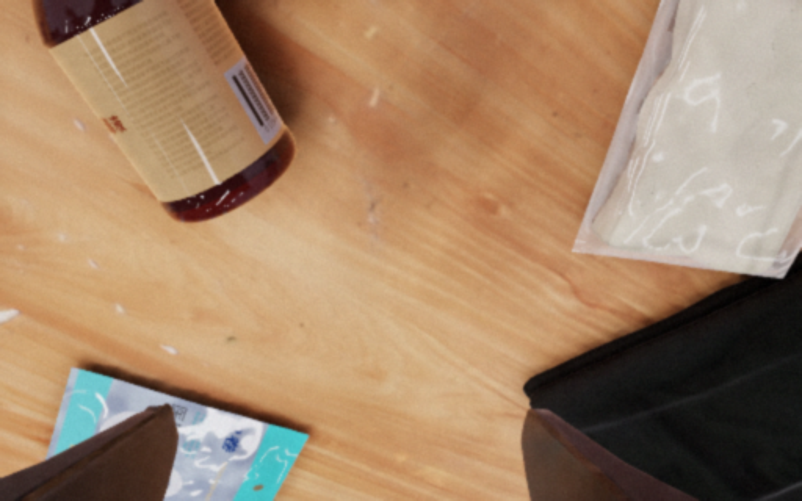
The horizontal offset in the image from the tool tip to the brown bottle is 5 cm left.
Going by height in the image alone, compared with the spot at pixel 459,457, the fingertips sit higher.
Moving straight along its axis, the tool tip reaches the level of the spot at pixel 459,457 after 7 cm.
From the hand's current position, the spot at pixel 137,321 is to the left.
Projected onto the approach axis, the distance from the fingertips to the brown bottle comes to 6 cm.
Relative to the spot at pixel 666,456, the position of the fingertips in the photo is higher.
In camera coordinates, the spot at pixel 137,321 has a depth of 25 cm.
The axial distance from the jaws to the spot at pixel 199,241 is 9 cm.
